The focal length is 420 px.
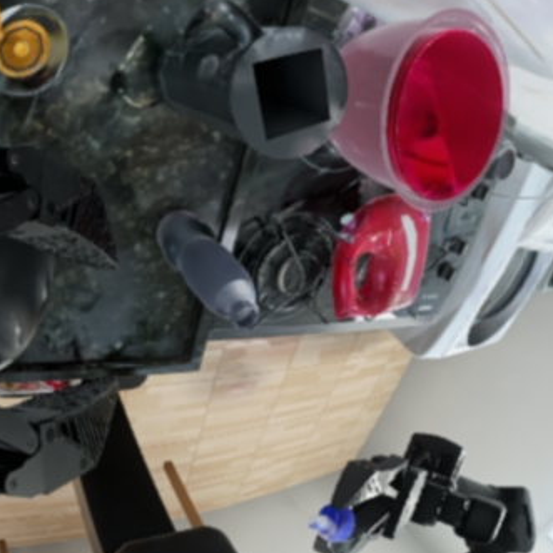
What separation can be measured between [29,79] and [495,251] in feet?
3.805

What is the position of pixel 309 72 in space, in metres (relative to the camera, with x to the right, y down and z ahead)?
(0.028, -0.166, 0.315)

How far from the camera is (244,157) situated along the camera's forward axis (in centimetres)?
51.3

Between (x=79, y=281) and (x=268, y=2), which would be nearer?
(x=268, y=2)

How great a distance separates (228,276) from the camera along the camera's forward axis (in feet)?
1.288

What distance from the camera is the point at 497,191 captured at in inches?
39.93

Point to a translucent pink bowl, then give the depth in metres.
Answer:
[355,127], 0.384 metres

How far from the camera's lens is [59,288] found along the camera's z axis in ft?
1.557

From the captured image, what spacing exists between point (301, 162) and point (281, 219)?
0.087 metres

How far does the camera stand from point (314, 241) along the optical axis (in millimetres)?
644

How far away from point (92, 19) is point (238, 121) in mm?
232

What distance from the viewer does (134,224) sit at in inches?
19.35

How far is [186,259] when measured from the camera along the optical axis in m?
0.432

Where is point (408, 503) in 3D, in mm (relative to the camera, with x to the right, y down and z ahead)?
(135, 230, 371)

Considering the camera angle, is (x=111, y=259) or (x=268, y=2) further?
(x=268, y=2)

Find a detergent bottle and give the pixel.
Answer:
[228, 278]

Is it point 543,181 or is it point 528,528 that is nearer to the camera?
point 528,528

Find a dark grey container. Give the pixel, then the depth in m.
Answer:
[294,86], 0.344 m

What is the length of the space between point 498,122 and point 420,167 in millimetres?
113

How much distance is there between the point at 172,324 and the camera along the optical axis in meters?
0.595
